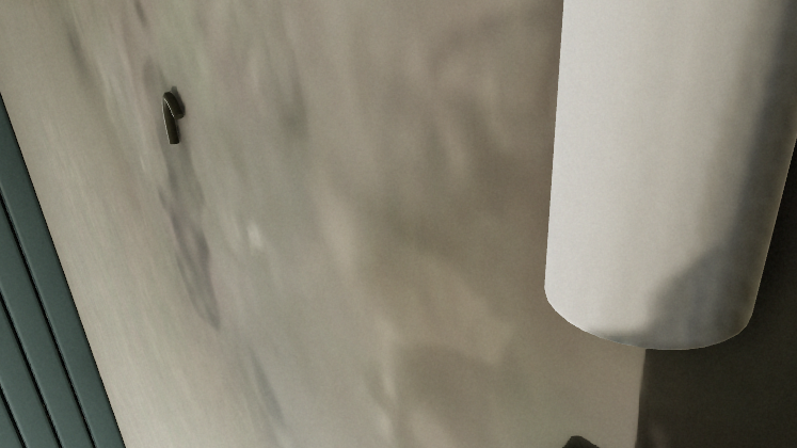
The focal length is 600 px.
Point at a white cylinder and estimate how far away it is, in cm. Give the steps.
Location: (685, 138)
Edges: (554, 131), (793, 147)
Apparent span = sqrt((793 - 554)**2 + (147 - 131)**2) = 240 px
True span ~ 4.0 cm
Distance = focal length * true span / apparent span = 600 * 4.0 / 240 = 10.0 cm
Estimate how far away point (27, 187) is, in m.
1.619
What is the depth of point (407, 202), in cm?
23.5
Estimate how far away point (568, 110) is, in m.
0.108
